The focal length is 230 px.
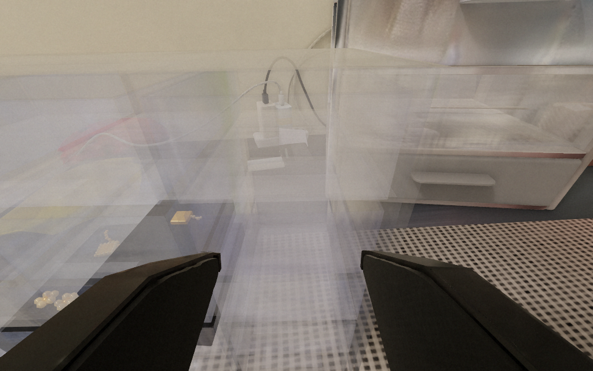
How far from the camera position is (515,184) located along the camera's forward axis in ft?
0.745

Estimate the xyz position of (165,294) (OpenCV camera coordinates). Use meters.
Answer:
(-0.022, 0.018, 0.038)

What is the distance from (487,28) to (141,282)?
24.3 cm

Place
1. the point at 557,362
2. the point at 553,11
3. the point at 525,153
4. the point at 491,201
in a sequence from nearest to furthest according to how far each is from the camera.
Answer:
the point at 557,362 → the point at 553,11 → the point at 525,153 → the point at 491,201

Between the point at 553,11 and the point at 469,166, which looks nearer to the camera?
the point at 553,11

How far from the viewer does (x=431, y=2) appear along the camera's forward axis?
160mm

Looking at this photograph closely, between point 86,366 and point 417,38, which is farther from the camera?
point 417,38

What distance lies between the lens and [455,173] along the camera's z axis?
22.7cm

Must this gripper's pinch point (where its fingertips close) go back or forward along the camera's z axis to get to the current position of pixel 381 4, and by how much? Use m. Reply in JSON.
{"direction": "forward", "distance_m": 0.097}

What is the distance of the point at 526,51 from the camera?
0.169 m

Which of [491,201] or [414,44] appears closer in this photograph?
[414,44]

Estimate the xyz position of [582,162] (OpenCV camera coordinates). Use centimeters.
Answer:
(26.5, -2.2, 21.1)

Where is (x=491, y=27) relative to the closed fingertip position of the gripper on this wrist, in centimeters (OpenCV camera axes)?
(14.1, -13.5, 9.7)

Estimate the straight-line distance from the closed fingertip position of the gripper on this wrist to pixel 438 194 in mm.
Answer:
232

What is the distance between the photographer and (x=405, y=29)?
17.0 cm

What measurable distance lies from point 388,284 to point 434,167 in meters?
0.218

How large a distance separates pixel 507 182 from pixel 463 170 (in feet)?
0.152

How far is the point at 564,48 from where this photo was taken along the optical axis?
0.166 meters

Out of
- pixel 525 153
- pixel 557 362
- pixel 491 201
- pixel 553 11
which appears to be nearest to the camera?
pixel 557 362

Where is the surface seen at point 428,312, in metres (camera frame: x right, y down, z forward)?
(0.020, 0.019, 0.034)

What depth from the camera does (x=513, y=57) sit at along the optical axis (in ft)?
0.564

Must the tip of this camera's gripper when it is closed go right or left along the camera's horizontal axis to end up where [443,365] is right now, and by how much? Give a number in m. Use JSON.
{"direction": "right", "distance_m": 0.020}

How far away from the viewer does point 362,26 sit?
0.563ft

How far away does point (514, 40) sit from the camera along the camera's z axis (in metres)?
0.166

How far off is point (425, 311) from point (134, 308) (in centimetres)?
4.1

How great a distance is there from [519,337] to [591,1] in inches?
10.01
